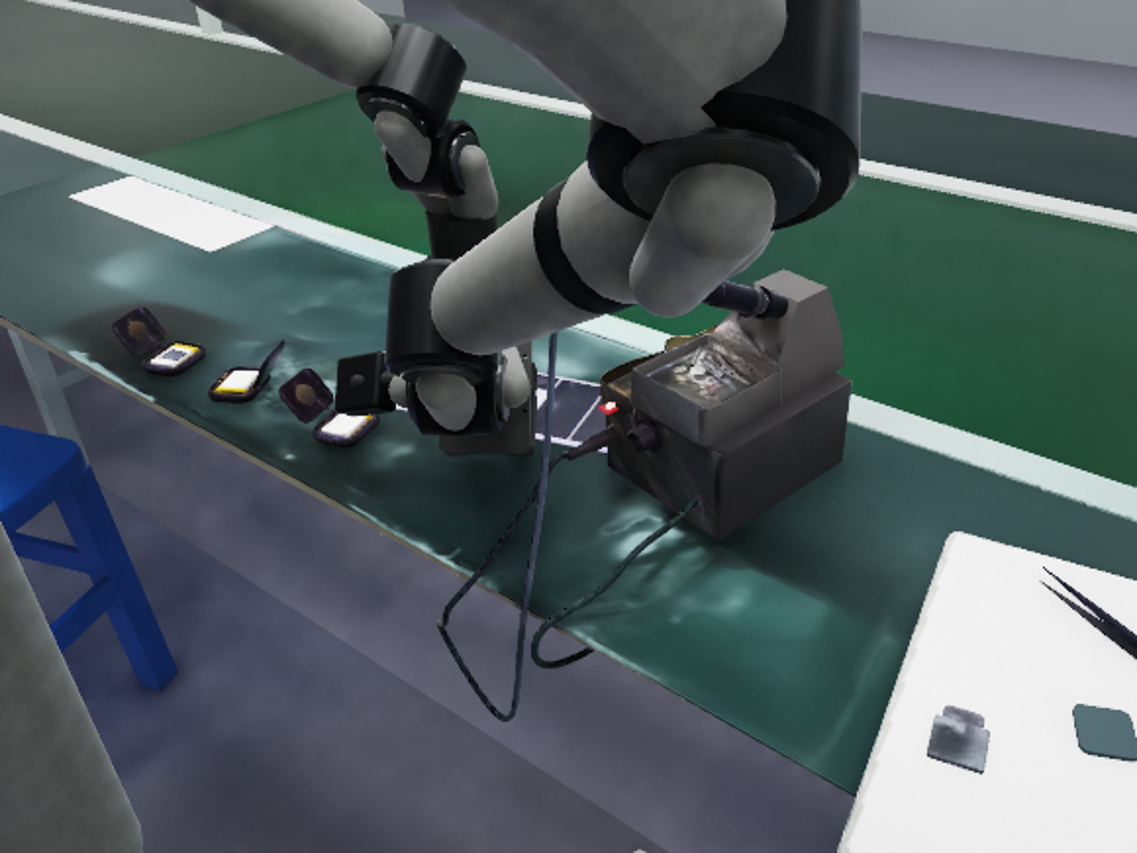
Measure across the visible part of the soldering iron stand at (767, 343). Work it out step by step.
Actual size ~ 15.6 cm
Edge pixels: (648, 415), (833, 304)
Apparent size = sqrt((833 - 648)**2 + (415 - 304)**2) = 216 px
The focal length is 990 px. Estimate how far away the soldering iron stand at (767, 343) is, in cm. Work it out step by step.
Depth = focal length * actual size / apparent size = 990 * 15.6 / 216 = 71.5 cm
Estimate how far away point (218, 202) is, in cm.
122.5
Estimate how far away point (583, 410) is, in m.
0.821
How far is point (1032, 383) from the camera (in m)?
0.856
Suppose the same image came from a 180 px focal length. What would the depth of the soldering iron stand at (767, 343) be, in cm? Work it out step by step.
Depth = focal length * actual size / apparent size = 180 * 15.6 / 216 = 13.0 cm
